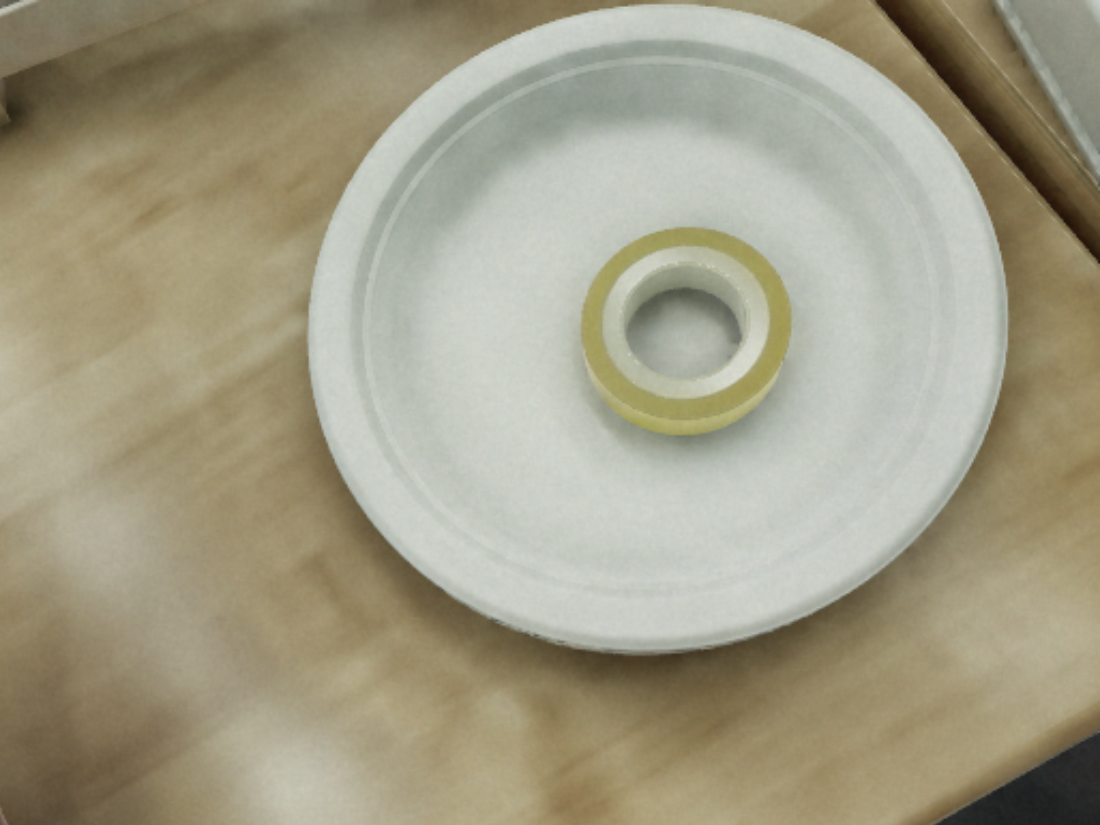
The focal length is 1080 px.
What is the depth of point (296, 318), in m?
0.286
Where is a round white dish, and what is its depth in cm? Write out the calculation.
Position in the image: (519, 463)
Edge pixels: (416, 568), (898, 86)
Apparent span = sqrt((898 - 416)^2 + (568 - 86)^2) = 682 px
Actual span: about 15.3 cm
Depth = focal length * actual span / apparent span = 1080 * 15.3 / 682 = 24.2 cm
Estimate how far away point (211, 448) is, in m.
0.283
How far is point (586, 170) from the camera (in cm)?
26.7
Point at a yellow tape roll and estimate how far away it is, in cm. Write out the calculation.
Position in the image: (732, 382)
Edge pixels: (581, 331), (790, 331)
Apparent span = 790 - 581 = 209 px
Actual span: about 4.5 cm
Depth = focal length * actual span / apparent span = 1080 * 4.5 / 209 = 23.3 cm
